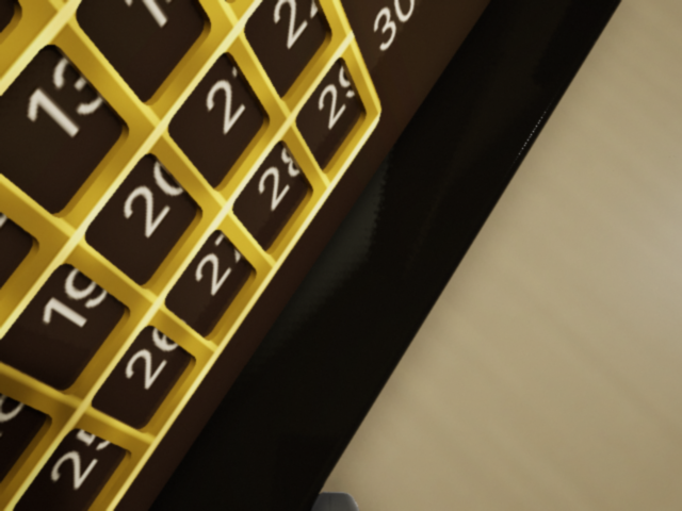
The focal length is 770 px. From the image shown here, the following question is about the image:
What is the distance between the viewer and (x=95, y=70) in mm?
60

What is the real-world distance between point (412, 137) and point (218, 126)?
0.124 ft

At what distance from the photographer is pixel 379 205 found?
103 mm

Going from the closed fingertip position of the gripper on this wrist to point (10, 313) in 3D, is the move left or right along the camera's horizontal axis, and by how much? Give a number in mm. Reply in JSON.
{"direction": "left", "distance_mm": 26}

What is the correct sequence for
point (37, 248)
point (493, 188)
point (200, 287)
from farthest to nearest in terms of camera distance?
point (493, 188) > point (200, 287) > point (37, 248)

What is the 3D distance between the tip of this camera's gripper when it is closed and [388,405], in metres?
0.021

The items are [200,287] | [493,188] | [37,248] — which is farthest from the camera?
[493,188]

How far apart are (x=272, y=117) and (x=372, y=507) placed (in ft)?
0.207

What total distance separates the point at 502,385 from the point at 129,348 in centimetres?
6.4

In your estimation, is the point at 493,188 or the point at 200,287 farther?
the point at 493,188

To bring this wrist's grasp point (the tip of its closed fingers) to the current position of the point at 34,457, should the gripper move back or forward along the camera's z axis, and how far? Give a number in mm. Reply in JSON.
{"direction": "back", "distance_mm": 33}

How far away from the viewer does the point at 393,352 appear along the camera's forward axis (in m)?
0.098

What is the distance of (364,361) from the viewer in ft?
0.320

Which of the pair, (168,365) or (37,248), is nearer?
(37,248)

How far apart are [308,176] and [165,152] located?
0.078 ft

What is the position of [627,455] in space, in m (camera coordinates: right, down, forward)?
(0.044, 0.030, 0.118)

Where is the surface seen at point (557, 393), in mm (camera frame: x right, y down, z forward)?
(34, 21, 120)

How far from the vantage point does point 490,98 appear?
108mm

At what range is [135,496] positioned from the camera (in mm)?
89

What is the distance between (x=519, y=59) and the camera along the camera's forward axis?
0.360 ft

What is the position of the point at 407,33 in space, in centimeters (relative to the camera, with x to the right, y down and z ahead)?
(0.8, -2.8, 9.7)

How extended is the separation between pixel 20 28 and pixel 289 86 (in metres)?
0.033

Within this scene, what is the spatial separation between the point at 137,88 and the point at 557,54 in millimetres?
67

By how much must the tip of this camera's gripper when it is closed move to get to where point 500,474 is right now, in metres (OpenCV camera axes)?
(0.025, -0.004, 0.011)

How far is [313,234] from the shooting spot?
0.098 m

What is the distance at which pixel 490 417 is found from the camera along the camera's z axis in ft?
0.388
